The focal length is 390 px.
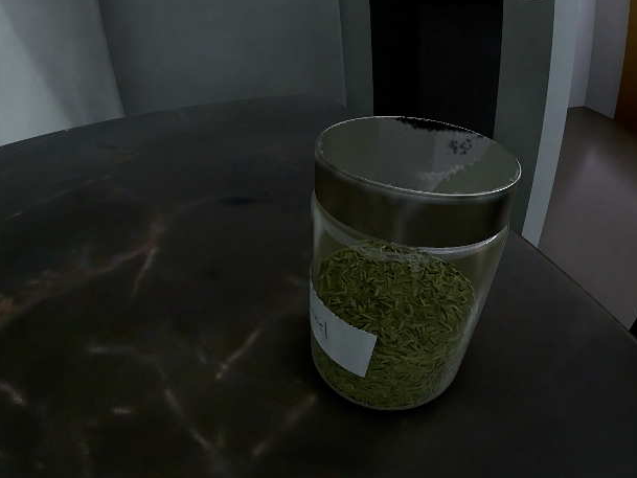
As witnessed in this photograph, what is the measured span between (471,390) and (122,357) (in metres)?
0.19

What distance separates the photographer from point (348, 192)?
12.0 centimetres

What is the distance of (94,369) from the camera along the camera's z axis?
0.603 ft

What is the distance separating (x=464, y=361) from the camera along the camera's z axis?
0.20m

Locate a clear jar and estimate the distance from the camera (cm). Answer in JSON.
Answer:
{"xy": [372, 321], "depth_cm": 13.9}

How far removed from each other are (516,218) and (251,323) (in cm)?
109.3

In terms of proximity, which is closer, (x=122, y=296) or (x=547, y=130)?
(x=122, y=296)

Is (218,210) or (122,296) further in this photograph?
(218,210)

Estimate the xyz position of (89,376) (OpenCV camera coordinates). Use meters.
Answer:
(-0.125, 0.074, 0.180)

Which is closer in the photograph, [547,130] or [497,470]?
[497,470]

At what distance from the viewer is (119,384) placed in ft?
0.58

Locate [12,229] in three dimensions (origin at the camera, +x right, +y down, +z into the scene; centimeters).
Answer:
(-29.2, -0.9, 29.5)

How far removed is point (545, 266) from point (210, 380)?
24.8 cm

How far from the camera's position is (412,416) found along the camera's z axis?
170 millimetres

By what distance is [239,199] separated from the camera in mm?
340

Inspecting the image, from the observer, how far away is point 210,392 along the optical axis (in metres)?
0.18

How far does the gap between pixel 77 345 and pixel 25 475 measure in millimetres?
86

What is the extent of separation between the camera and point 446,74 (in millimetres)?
468
